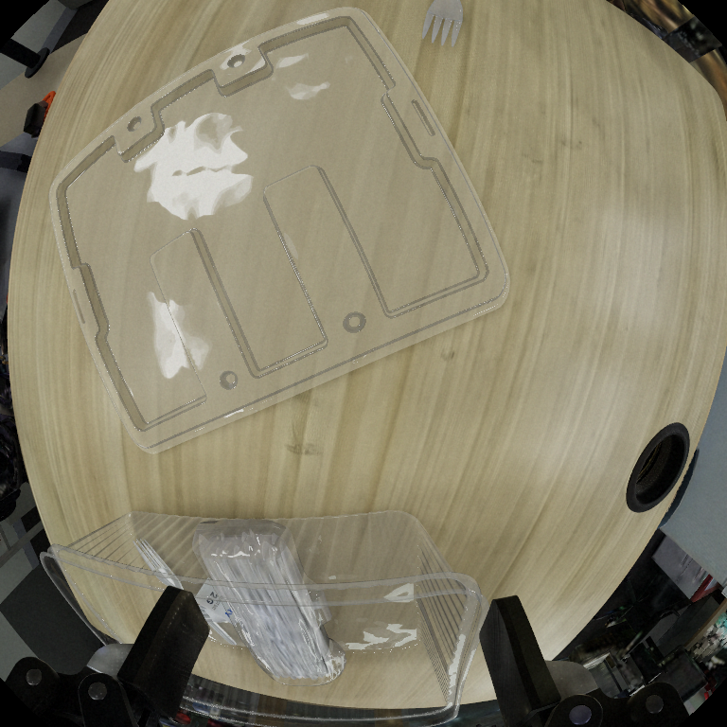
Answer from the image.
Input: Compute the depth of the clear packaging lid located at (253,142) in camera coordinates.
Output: 6.2 inches
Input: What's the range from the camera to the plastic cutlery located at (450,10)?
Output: 5.1 inches
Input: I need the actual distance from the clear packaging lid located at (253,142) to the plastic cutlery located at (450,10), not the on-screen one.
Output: 6.8 inches
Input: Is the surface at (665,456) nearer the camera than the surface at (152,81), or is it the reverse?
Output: The surface at (152,81)
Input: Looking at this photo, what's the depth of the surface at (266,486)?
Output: 8.0 inches
